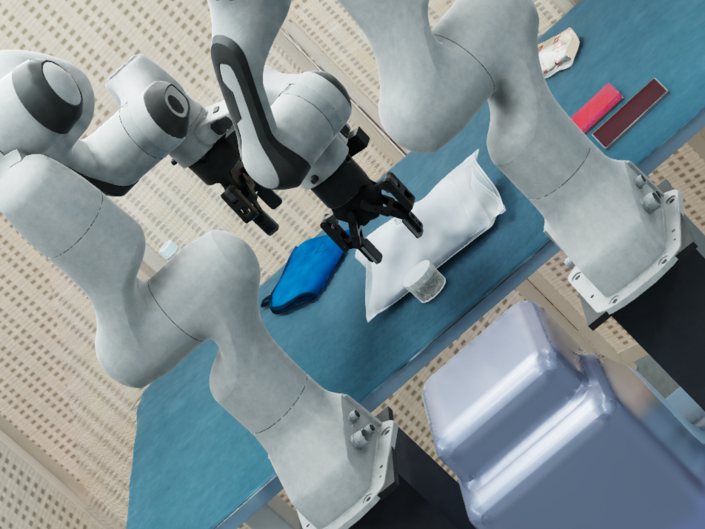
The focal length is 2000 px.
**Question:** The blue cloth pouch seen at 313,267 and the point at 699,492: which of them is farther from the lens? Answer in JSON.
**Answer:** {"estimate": "blue cloth pouch seen at 313,267"}

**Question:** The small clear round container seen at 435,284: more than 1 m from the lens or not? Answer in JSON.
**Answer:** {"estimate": true}

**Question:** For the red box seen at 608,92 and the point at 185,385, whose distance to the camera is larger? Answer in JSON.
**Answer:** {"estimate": "point at 185,385"}

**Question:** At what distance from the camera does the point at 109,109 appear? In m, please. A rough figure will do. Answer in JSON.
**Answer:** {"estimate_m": 3.5}

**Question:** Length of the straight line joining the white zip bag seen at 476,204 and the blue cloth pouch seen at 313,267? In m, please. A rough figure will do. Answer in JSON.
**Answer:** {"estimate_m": 0.5}

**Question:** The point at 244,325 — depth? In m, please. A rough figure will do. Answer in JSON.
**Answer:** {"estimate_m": 2.6}

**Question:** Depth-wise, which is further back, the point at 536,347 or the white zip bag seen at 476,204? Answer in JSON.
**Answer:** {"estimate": "white zip bag seen at 476,204"}

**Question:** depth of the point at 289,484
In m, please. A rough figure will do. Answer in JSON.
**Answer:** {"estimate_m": 2.7}

